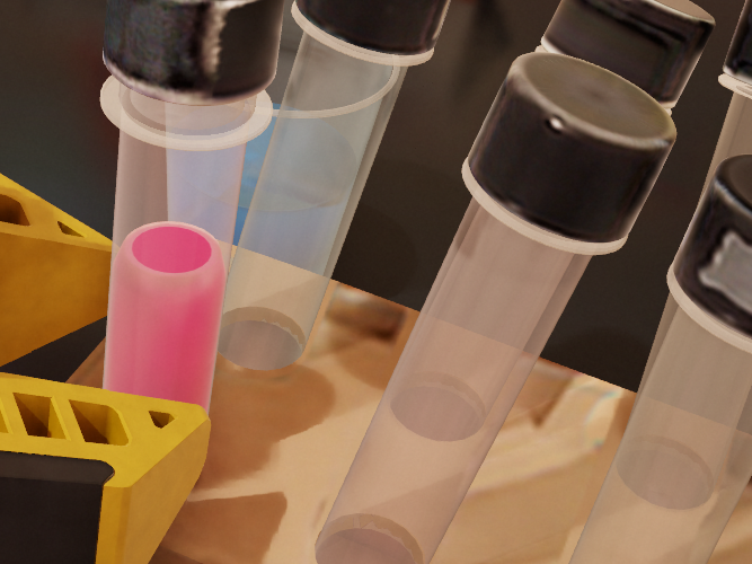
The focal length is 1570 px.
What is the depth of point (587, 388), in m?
0.364
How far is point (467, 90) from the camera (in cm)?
60.8
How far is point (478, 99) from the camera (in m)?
0.604
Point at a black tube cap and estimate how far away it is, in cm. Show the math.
Location: (169, 33)
Endpoints: (106, 6), (281, 25)
Apparent size = sqrt((281 - 106)**2 + (25 - 6)**2) = 176 px
Actual size ~ 3.0 cm
Depth = focal length * actual size / apparent size = 1570 * 3.0 / 176 = 26.8 cm
